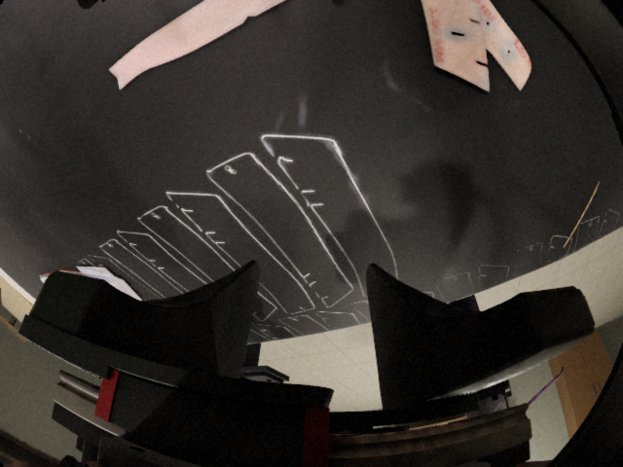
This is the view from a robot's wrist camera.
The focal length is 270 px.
At what distance from the camera does the spot at pixel (258, 159) appear?
A) 20 centimeters
B) 42 centimeters
Answer: A
Distance, the spot at pixel (558, 69) to the spot at pixel (124, 222)?
A) 31 centimeters
B) 45 centimeters
C) 21 centimeters
D) 67 centimeters
Answer: B
Could you estimate how far the spot at pixel (66, 375) is from the camera?
A) 5 centimeters
B) 3 centimeters
C) 1 centimeter
Answer: B
